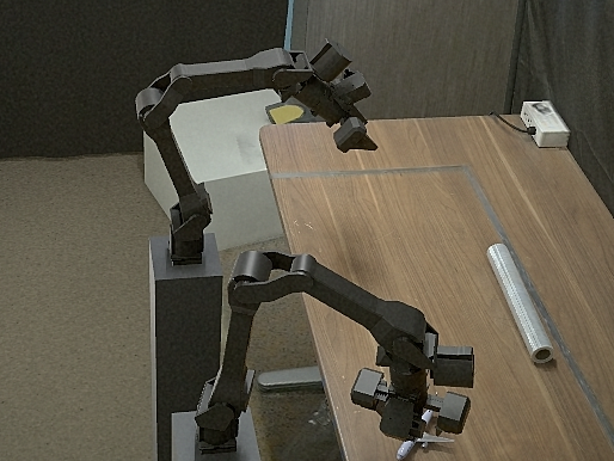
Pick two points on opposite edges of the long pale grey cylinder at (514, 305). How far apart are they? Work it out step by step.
Actual size ≈ 8.5 cm
Endpoints: (489, 317), (530, 298)
Apparent size = √((530 - 489)² + (317 - 298)²) = 45 px
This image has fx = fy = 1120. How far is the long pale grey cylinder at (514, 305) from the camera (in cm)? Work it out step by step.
Distance from the camera = focal length × actual size / apparent size = 1120 × 8.5 / 45 = 211.6 cm
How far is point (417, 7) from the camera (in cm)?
400.7
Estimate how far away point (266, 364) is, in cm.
330.5
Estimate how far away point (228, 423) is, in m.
1.850
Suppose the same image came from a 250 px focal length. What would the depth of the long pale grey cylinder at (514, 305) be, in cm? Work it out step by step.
Distance from the camera = focal length × actual size / apparent size = 250 × 8.5 / 45 = 47.2 cm
